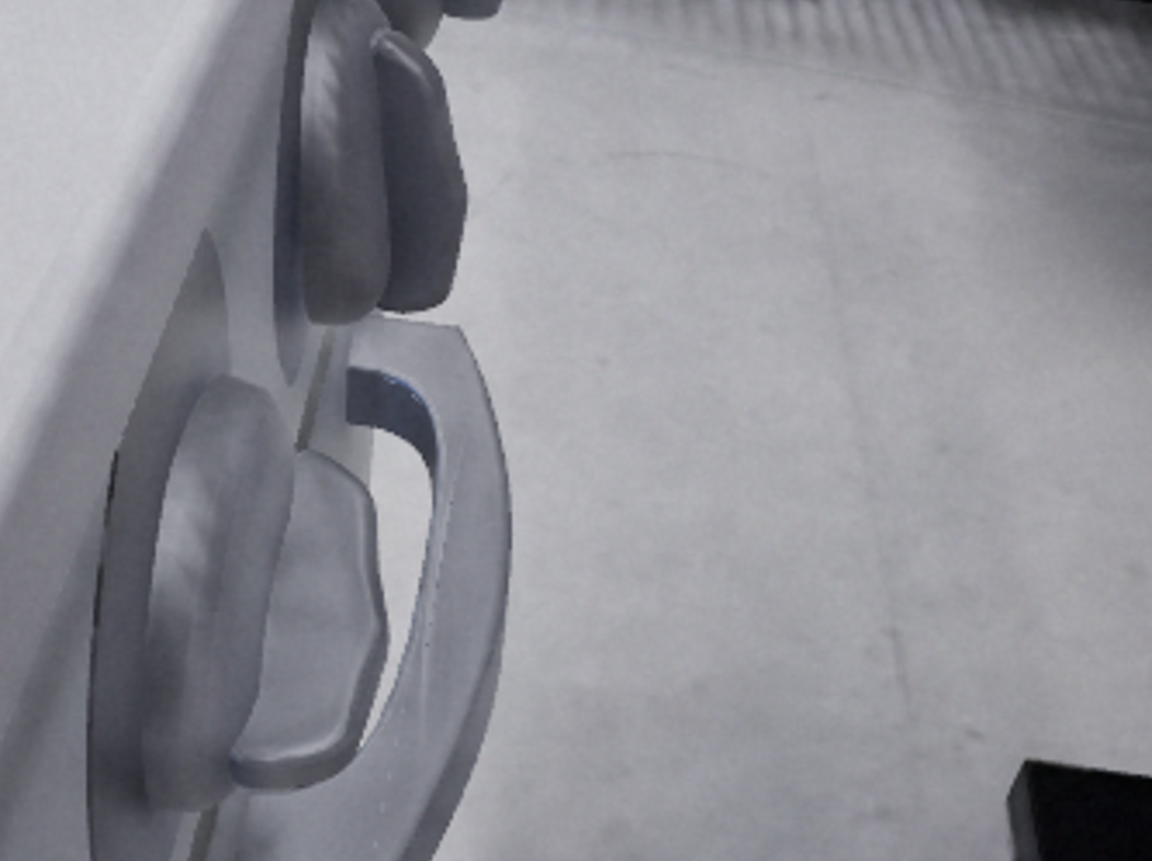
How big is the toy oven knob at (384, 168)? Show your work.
True size ≈ 3.2 cm
Edges: (384, 18), (384, 311)
Size in pixels = 311 - 18 = 293 px
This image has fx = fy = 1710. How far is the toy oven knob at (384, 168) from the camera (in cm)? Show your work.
Depth = focal length × true size / size in pixels = 1710 × 3.2 / 293 = 18.7 cm
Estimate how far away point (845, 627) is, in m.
0.751
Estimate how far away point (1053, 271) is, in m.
1.034
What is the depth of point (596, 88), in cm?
110.6
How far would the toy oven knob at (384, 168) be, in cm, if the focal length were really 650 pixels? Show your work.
Depth = focal length × true size / size in pixels = 650 × 3.2 / 293 = 7.1 cm
